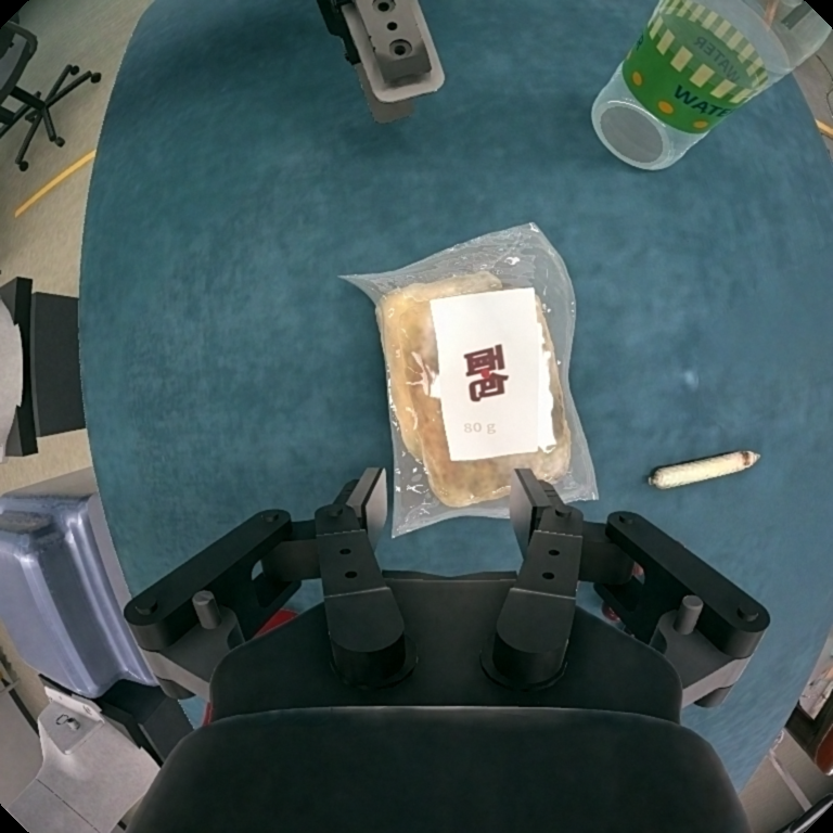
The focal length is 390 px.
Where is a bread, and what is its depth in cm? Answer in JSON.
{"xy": [482, 328], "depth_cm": 16.3}
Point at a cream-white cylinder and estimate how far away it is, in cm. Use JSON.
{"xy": [673, 479], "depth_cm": 19.9}
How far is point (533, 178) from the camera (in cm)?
19.8
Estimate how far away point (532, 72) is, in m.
0.19
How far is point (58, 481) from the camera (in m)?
0.42
